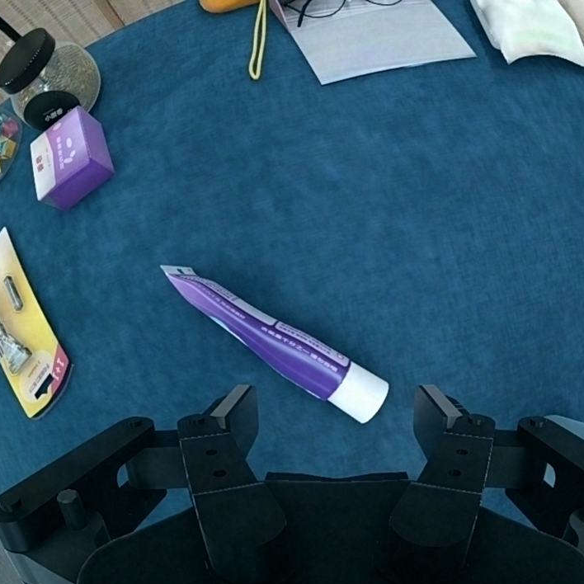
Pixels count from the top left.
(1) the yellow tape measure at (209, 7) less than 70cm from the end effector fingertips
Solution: Yes.
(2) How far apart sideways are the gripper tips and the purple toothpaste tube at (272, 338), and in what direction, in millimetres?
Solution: Left by 39mm.
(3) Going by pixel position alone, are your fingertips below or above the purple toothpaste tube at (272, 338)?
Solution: Below.
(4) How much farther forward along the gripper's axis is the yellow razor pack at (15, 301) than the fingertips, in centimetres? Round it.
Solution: 10cm.
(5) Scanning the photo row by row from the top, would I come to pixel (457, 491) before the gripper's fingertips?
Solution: No.
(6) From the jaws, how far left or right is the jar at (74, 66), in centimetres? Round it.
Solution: Left by 23cm.
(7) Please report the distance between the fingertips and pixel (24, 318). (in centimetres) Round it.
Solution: 32cm.
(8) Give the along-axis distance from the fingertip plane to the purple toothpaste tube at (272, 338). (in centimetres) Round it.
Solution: 8cm.
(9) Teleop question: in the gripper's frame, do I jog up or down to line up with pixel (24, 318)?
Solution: Up.
